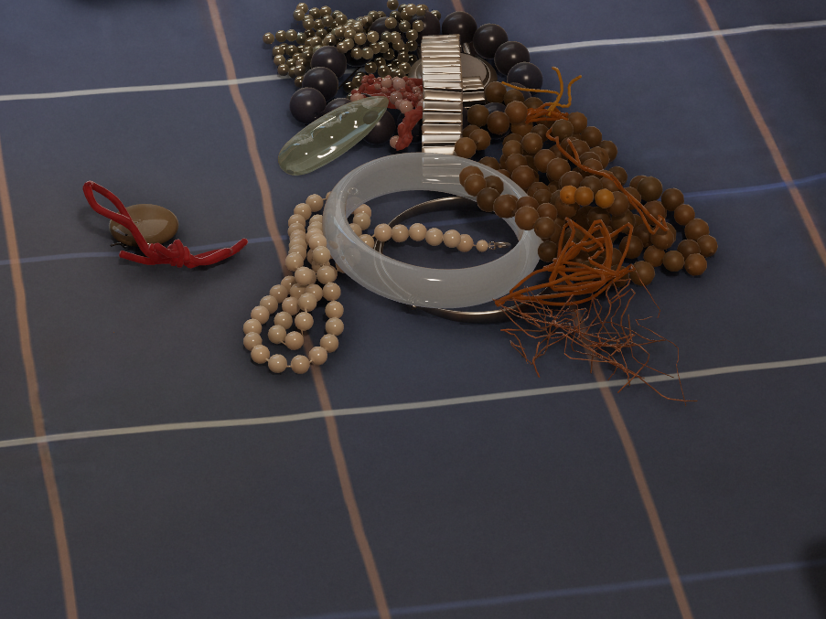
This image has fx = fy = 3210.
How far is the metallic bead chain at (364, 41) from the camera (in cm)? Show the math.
Actual size: about 5.2 cm
Edge pixels: (275, 46), (415, 39)
Size in the image = sqrt((415 - 275)^2 + (46 - 39)^2) = 140 px
Distance = focal length * actual size / size in the image = 3210 * 5.2 / 140 = 119.2 cm
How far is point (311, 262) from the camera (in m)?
1.087
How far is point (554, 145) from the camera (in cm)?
113.6
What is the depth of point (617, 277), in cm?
106.6
